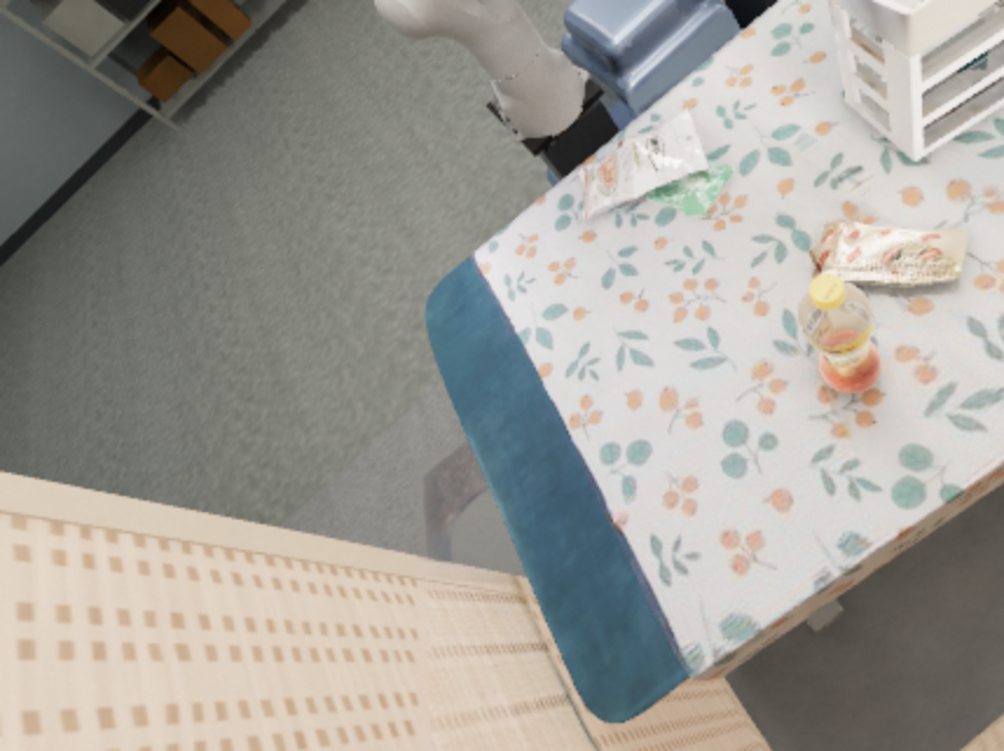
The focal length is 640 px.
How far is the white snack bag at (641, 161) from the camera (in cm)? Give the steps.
Real span ≈ 20.4 cm
Edges: (583, 185), (698, 138)
Span in pixels = √((698 - 583)² + (185 - 138)²) = 124 px
Distance from the camera = focal length · real span / span in pixels = 640 · 20.4 / 124 = 105.3 cm
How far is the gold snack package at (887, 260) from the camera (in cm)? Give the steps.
Real span ≈ 7.1 cm
Edges: (886, 284), (890, 227)
Span in pixels = √((890 - 886)² + (284 - 227)²) = 57 px
Distance from the camera = focal length · real span / span in pixels = 640 · 7.1 / 57 = 79.7 cm
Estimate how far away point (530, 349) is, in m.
0.983
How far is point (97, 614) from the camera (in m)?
0.415
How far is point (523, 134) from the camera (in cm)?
117.6
